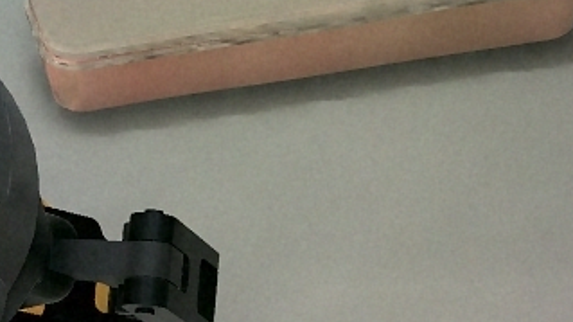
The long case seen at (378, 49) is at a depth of 111.8 cm.
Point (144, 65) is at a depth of 109.9 cm.
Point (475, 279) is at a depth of 103.5 cm.
